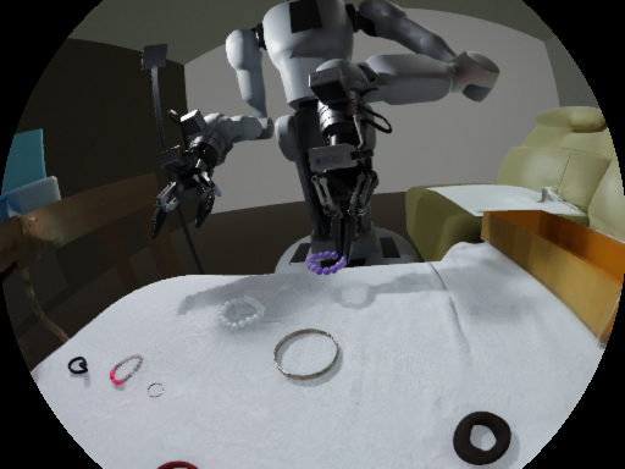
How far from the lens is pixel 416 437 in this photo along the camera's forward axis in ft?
0.300

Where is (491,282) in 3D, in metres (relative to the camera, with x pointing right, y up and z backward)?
(0.254, -0.069, -0.229)

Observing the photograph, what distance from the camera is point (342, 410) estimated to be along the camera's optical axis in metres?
0.129

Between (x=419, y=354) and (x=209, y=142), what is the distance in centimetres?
47.5

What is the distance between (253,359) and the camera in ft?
0.639

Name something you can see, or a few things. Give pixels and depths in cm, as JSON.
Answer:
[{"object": "white bead bracelet", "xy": [228, 326], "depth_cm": 23.9}, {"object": "purple bead bracelet", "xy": [326, 271], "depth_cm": 25.6}, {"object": "dark hair tie", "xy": [464, 426], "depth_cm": 7.8}, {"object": "orange tray", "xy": [554, 242], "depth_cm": 26.7}]

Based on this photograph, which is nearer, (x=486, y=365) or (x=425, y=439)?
(x=425, y=439)

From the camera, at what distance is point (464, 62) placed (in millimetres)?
267

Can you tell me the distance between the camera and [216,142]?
391 millimetres

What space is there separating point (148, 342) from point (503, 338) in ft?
1.448

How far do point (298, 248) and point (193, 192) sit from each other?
1.899ft

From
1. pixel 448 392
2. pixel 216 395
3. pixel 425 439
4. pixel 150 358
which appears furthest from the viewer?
pixel 150 358

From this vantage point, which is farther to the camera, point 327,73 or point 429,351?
point 327,73

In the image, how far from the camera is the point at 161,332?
0.786ft

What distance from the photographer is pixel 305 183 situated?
65.0 centimetres

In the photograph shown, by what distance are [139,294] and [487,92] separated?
2.917 feet

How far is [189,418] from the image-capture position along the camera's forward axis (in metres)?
0.121

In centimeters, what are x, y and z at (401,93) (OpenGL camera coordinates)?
(15.3, 24.4, -29.8)
